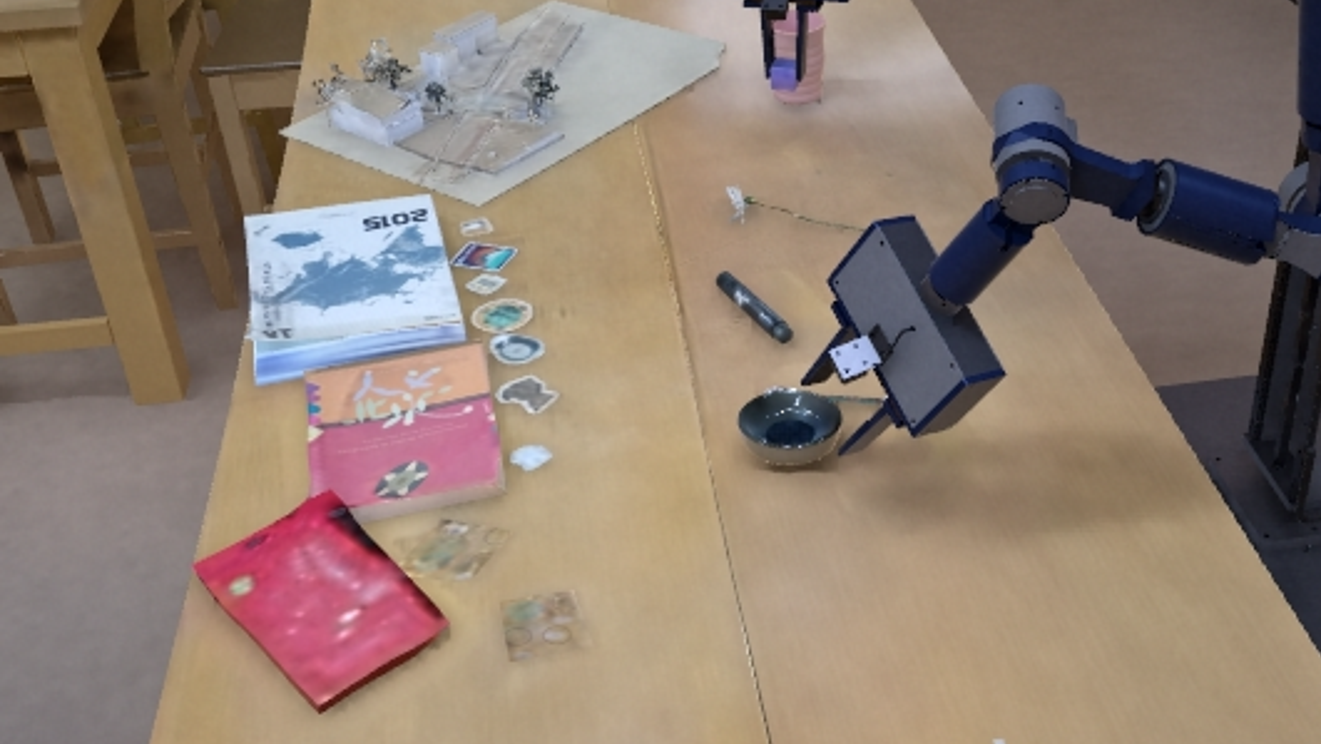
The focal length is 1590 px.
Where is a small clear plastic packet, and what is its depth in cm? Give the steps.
Position in the image: (548, 615)
Edges: (505, 631), (584, 617)
Apparent size = sqrt((584 - 505)^2 + (631 - 617)^2) = 80 px
True size: about 6.2 cm
Depth = focal length * true size / apparent size = 1590 * 6.2 / 80 = 123.2 cm
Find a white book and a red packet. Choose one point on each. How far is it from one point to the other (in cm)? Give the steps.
White book: at (379, 292), depth: about 162.2 cm
Red packet: at (317, 610), depth: about 126.2 cm
Offset across the image: about 27.4 cm
Depth offset = 162.2 - 126.2 = 36.0 cm
Total distance = sqrt(offset across the image^2 + depth offset^2) = sqrt(27.4^2 + 36.0^2) = 45.2 cm
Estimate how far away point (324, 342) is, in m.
1.541
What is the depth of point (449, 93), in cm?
207.1
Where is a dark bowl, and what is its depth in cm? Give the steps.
Position in the image: (784, 439)
Edges: (739, 427), (840, 427)
Apparent size = 840 - 739 = 101 px
True size: about 9.0 cm
Depth = focal length * true size / apparent size = 1590 * 9.0 / 101 = 141.7 cm
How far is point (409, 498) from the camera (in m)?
1.366
